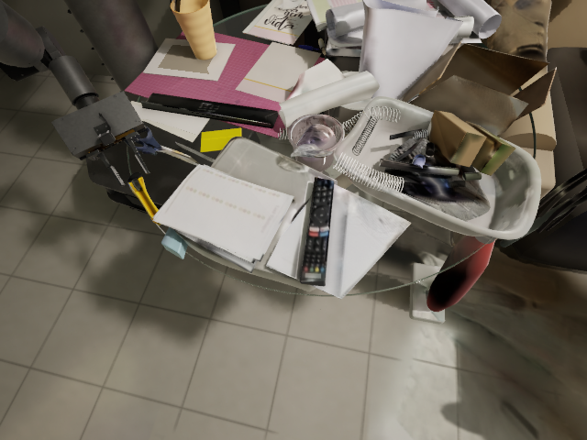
d(the patterned white sheets at [224, 217], the sheet at [182, 66]):
21.1 inches.
measured depth of the sheet at [182, 66]:
34.3 inches.
the patterned white sheets at [224, 217] depth estimate:
22.7 inches.
depth to the point at [159, 355]:
48.1 inches.
Euclidean distance the black tv remote at [322, 226] to the yellow utility knife at [136, 184]:
16.1 inches.
the black tv remote at [322, 226] depth from viewpoint:
21.3 inches.
